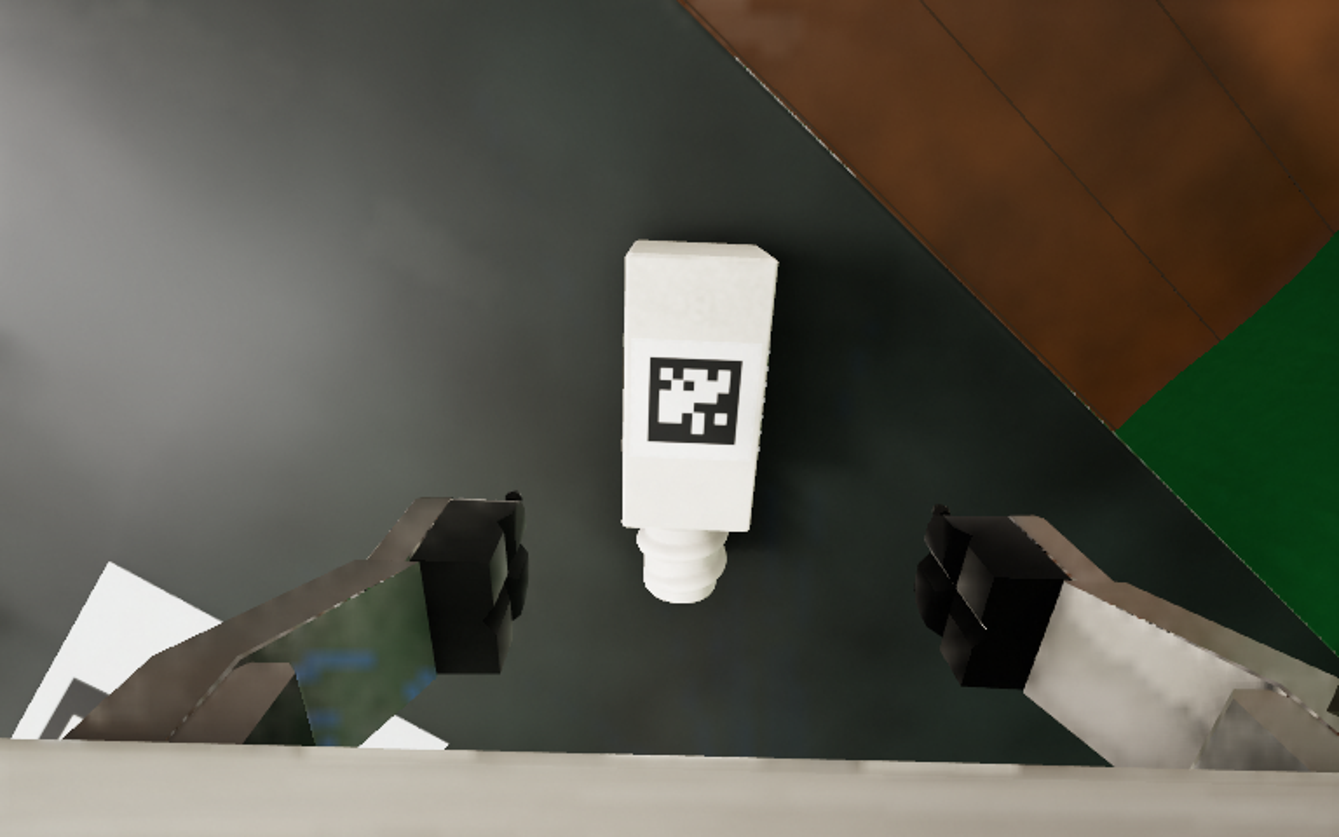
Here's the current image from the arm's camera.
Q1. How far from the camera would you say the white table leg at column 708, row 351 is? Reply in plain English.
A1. The white table leg at column 708, row 351 has a depth from the camera of 12 centimeters.

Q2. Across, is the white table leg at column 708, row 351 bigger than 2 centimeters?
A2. yes

